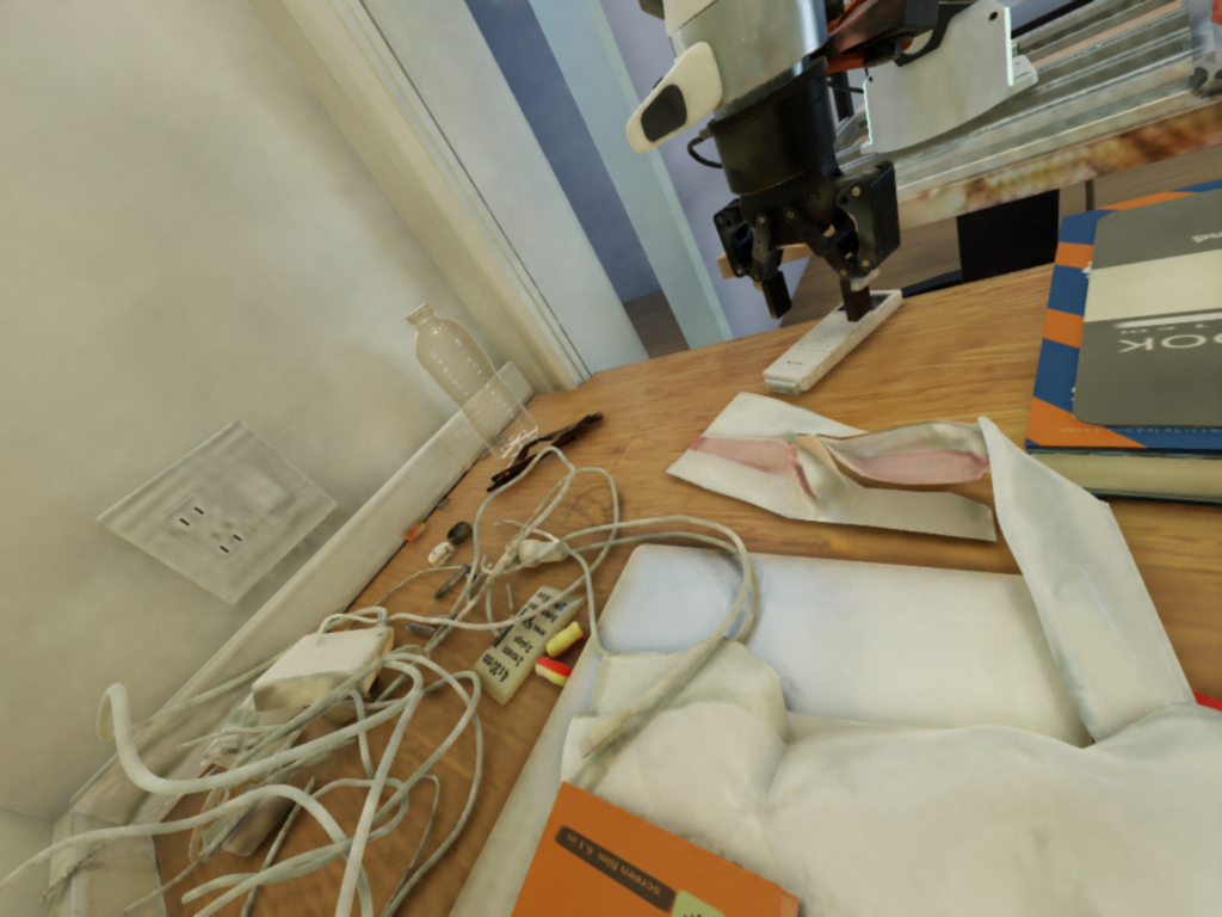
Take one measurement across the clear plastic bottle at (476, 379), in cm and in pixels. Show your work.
Actual size ≈ 6.0 cm
Endpoints: (452, 400), (493, 366)
Size in the image = √((493 - 452)² + (400 - 366)²) = 53 px
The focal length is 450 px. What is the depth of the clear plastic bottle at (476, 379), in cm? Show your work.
Depth = focal length · actual size / size in the image = 450 · 6.0 / 53 = 50.9 cm
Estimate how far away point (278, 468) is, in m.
0.446
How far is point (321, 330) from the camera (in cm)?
48.8
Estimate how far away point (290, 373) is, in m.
0.464
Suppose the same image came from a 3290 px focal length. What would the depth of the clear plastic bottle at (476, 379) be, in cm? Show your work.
Depth = focal length · actual size / size in the image = 3290 · 6.0 / 53 = 372.5 cm
